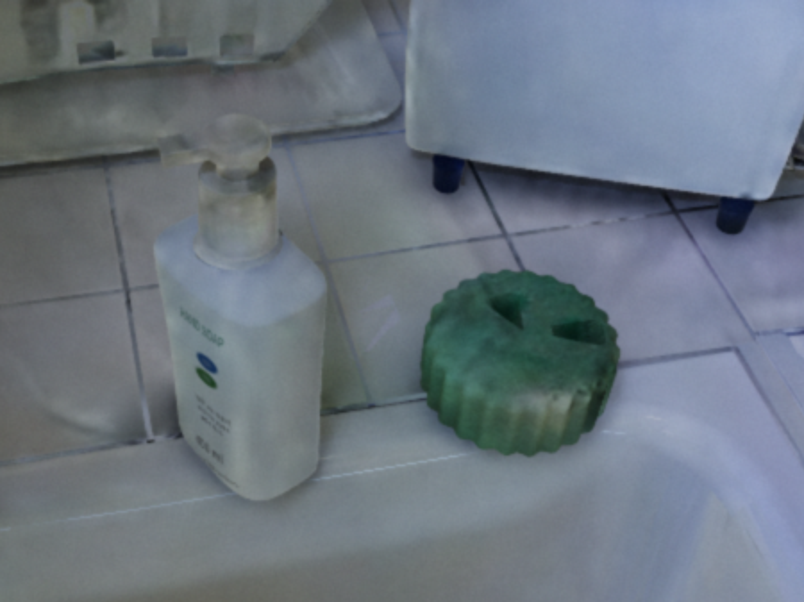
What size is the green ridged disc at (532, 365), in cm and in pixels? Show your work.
Real size ≈ 9.6 cm
Opposite edges: (423, 341), (612, 384)
Size in pixels = sqrt((612 - 423)^2 + (384 - 341)^2) = 194 px
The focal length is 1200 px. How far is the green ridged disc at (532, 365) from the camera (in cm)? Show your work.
Distance = focal length * real size / size in pixels = 1200 * 9.6 / 194 = 59.4 cm
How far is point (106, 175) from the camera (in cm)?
73.8
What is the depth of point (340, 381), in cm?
63.6
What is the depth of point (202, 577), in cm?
63.0
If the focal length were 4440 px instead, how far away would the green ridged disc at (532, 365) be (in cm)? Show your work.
Distance = focal length * real size / size in pixels = 4440 * 9.6 / 194 = 219.7 cm
